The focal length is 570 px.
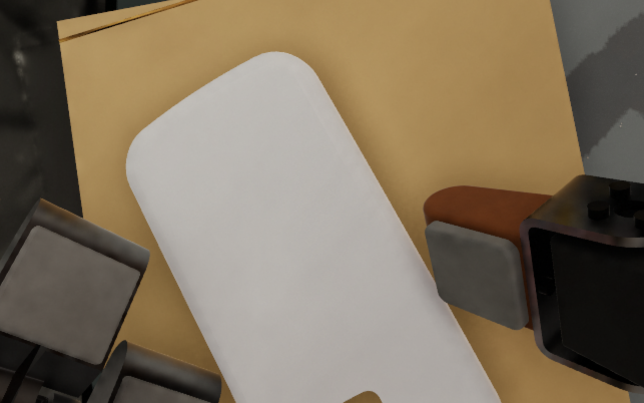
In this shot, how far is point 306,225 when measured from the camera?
15.2 centimetres

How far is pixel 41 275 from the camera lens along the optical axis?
125 mm

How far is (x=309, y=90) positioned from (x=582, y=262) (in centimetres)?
8.0

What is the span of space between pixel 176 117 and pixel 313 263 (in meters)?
0.057

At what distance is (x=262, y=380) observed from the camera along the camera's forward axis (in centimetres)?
15.4

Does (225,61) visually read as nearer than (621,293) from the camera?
No

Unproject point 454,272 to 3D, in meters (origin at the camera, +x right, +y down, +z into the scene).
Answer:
(0.031, 0.016, 0.133)

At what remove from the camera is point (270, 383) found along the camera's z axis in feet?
0.505

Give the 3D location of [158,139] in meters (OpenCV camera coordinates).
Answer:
(-0.046, -0.018, 0.163)

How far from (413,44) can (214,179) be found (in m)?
0.071

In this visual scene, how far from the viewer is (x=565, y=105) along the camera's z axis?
0.162 metres

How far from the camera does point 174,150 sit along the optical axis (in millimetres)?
161

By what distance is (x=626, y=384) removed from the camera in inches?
4.47

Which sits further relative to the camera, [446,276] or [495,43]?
[495,43]

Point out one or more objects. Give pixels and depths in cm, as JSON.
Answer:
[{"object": "white back cover", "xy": [324, 243], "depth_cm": 15.1}]

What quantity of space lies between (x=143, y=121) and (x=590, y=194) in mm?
136

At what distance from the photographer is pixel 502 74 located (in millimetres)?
166

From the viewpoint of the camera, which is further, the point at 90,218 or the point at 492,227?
the point at 90,218
